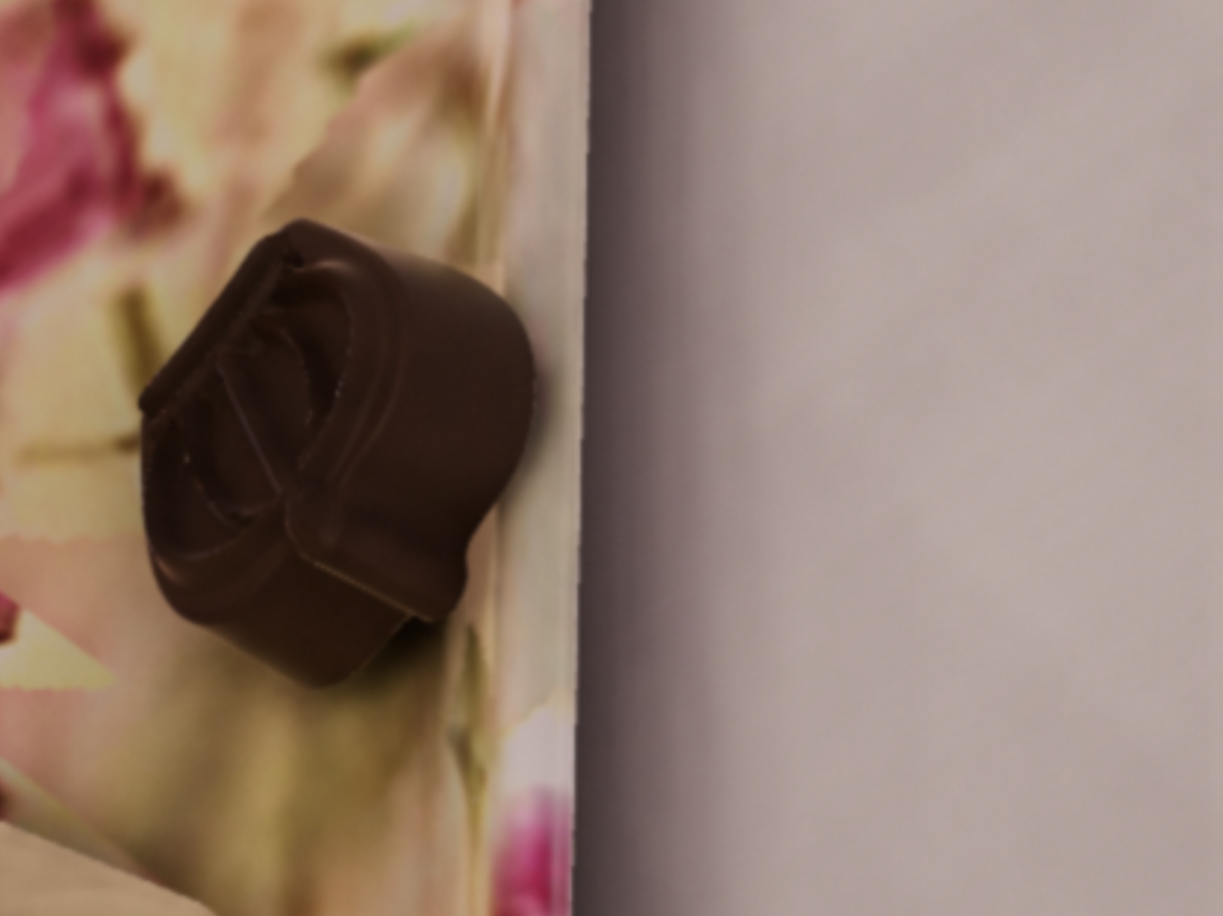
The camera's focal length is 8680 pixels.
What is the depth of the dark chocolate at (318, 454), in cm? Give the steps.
Real size ≈ 2.8 cm
Edges: (234, 650), (406, 250)
Size in pixels = sqrt((406 - 234)^2 + (650 - 250)^2) = 435 px
Depth = focal length * real size / size in pixels = 8680 * 2.8 / 435 = 55.9 cm
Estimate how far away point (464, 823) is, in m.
0.545
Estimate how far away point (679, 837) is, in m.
0.551
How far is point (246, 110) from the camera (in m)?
0.587
